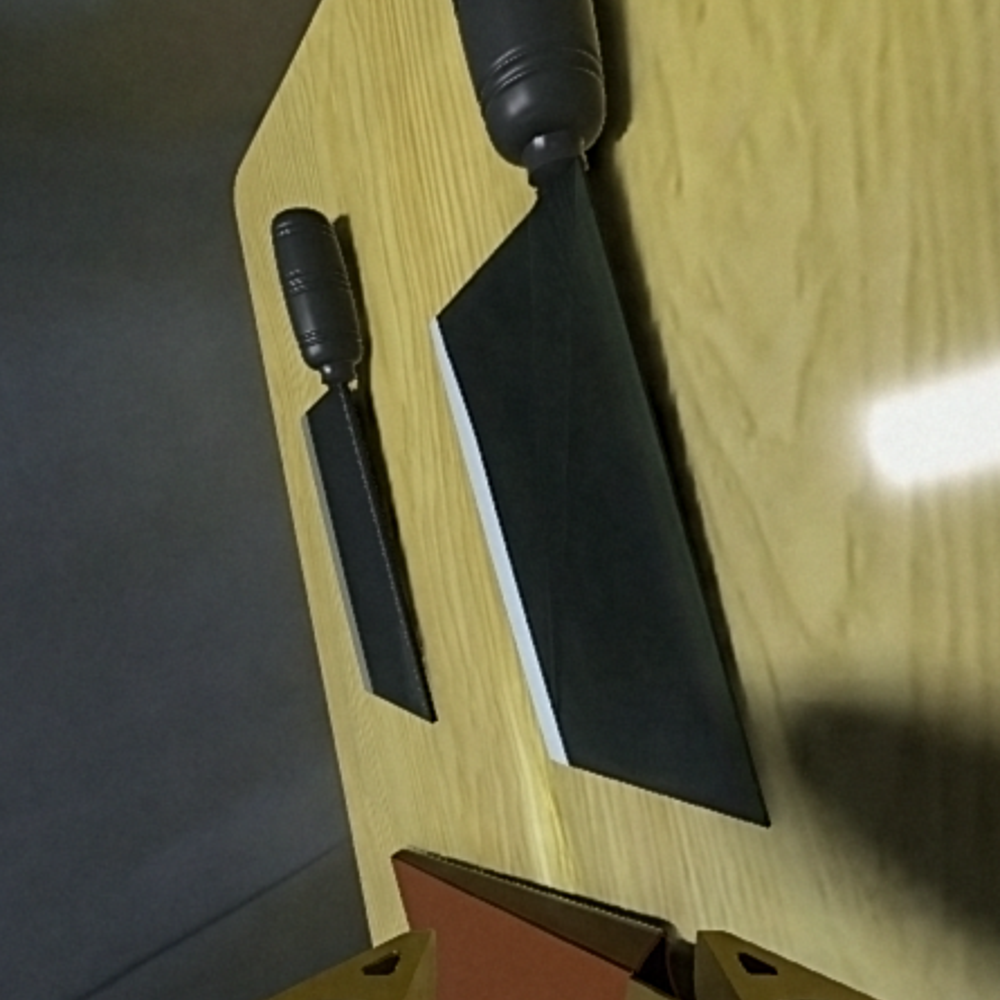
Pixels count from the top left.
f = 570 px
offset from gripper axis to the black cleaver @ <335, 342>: left 4.2 inches and up 5.1 inches
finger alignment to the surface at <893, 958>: right 3.3 inches and down 1.5 inches
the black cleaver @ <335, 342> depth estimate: 11.2 inches
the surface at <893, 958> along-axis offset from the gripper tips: 1.2 inches
